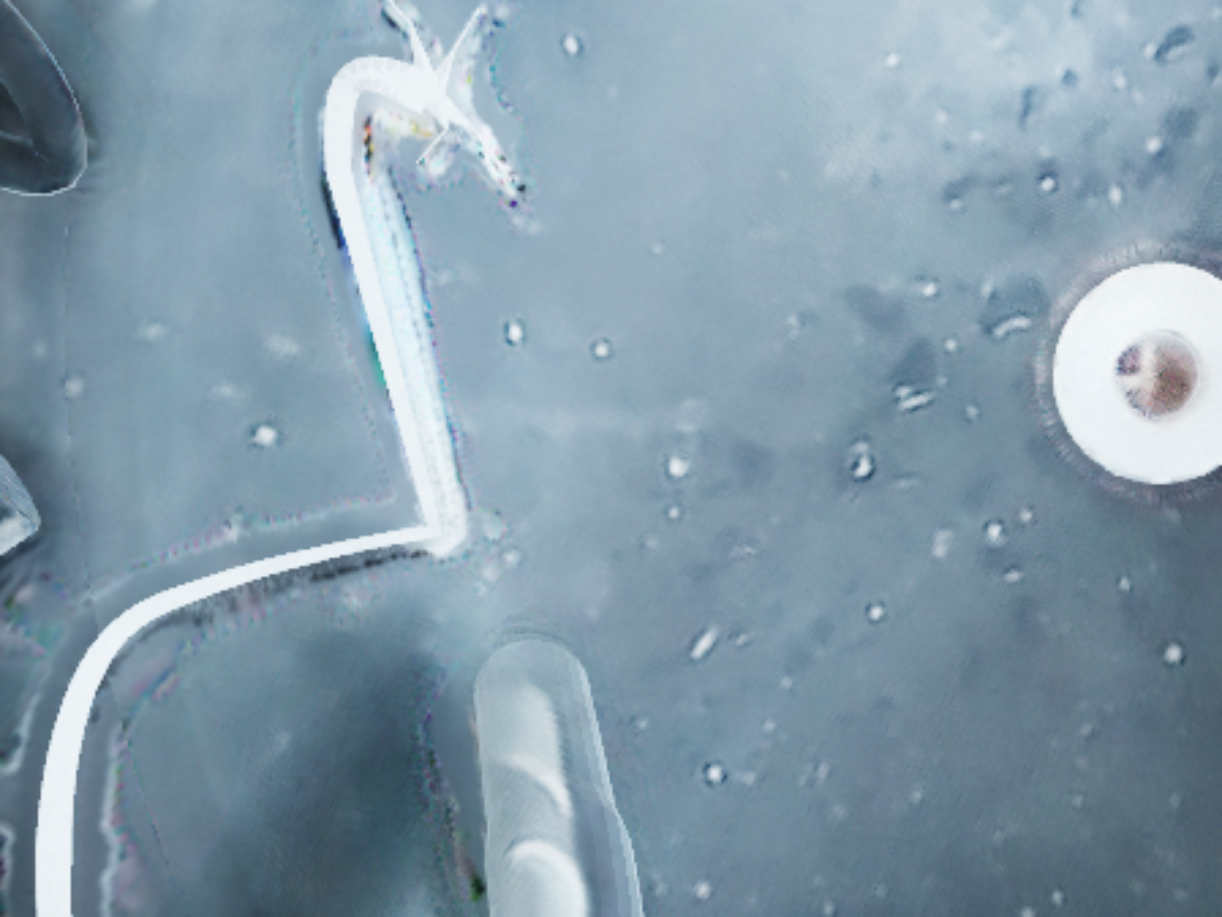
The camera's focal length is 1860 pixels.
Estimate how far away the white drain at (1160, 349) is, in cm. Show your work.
Physical span ≈ 6.0 cm
Edge pixels: (1160, 264), (1160, 483)
Apparent span = 483 − 264 = 219 px
Depth = focal length × physical span / apparent span = 1860 × 6.0 / 219 = 51.0 cm
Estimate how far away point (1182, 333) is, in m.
0.51
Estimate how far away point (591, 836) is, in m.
0.31
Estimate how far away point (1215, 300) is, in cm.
50.9
